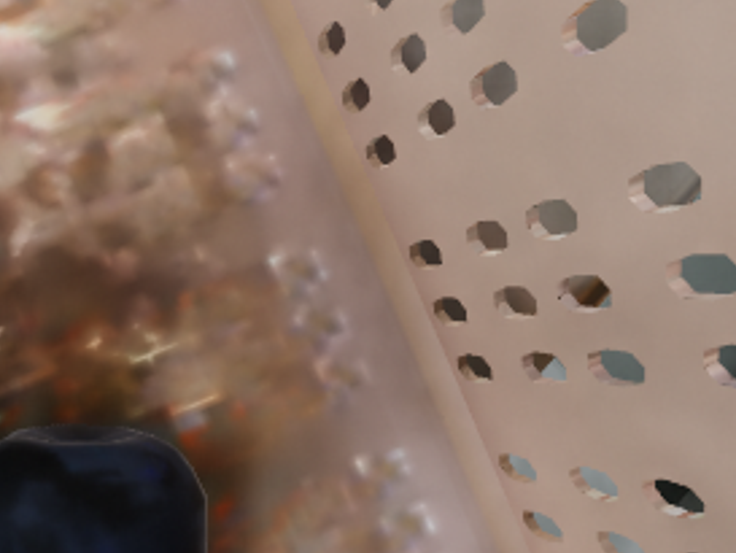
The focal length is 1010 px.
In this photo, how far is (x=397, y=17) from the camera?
0.427ft

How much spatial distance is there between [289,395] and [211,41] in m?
0.059

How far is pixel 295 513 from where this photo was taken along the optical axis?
16.5 cm

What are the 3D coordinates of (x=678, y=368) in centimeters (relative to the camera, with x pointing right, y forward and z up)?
(3.0, 11.2, -0.9)

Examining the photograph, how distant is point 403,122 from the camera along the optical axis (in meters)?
0.140

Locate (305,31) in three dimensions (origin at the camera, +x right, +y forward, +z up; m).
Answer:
(-0.010, 0.154, 0.037)

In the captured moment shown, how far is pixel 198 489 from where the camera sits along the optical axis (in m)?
0.138

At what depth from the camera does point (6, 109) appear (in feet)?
0.515

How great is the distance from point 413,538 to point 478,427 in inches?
0.91

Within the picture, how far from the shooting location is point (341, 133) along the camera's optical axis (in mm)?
158

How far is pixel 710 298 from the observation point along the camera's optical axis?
10.4 cm

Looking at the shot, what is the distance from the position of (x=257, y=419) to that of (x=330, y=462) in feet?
0.044

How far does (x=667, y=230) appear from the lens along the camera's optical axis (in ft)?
0.343

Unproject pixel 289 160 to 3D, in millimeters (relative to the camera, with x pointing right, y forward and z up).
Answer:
(-13, 164, 19)

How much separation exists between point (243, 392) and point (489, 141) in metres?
0.062

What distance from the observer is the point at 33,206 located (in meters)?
0.158
